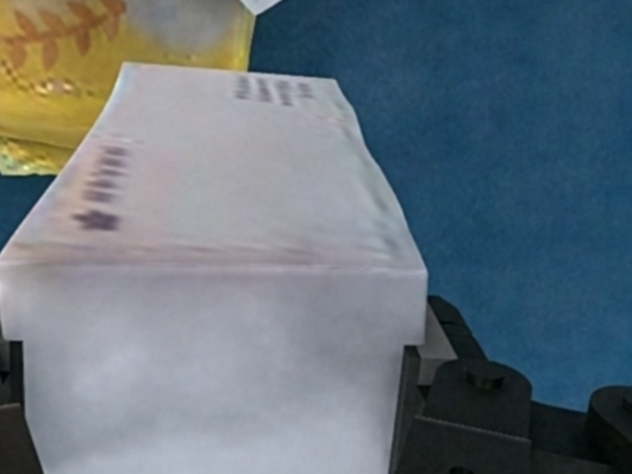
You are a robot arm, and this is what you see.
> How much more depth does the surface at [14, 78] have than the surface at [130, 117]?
About 130 millimeters
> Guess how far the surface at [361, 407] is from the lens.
About 128 millimeters
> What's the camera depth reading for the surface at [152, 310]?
About 118 millimeters
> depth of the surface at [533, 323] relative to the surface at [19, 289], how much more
About 277 millimeters
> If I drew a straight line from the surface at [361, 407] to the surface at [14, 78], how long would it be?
About 227 millimeters
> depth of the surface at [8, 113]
About 316 millimeters
